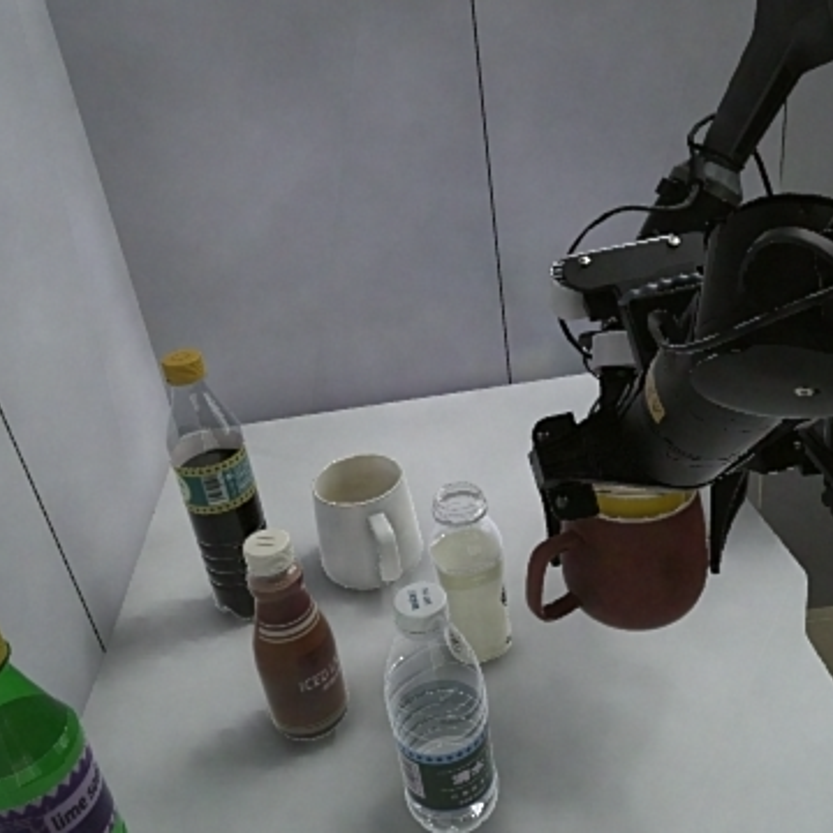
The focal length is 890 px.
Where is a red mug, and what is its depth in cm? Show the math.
Location: (662, 579)
Edge pixels: (525, 595), (707, 552)
Size in pixels = √((707 − 525)² + (595 − 552)²) = 187 px
Real size ≈ 11.3 cm
Distance from the camera = focal length × real size / size in pixels = 890 × 11.3 / 187 = 53.8 cm
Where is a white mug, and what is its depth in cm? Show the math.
Location: (380, 517)
Edge pixels: (347, 455), (380, 587)
Size in pixels = √((380 − 347)² + (587 − 455)²) = 136 px
Real size ≈ 12.3 cm
Distance from the camera = focal length × real size / size in pixels = 890 × 12.3 / 136 = 80.5 cm
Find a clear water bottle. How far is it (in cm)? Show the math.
Location: (438, 792)
Edge pixels: (388, 714), (485, 701)
Size in pixels = √((485 − 388)² + (714 − 701)²) = 98 px
Real size ≈ 5.8 cm
Distance from the camera = focal length × real size / size in pixels = 890 × 5.8 / 98 = 52.7 cm
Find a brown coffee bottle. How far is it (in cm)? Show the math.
Location: (281, 600)
Edge pixels: (252, 645), (328, 622)
Size in pixels = √((328 − 252)² + (645 − 622)²) = 79 px
Real size ≈ 5.3 cm
Distance from the camera = focal length × real size / size in pixels = 890 × 5.3 / 79 = 59.7 cm
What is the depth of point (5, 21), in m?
0.76
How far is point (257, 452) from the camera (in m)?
1.02
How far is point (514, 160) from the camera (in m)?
1.00
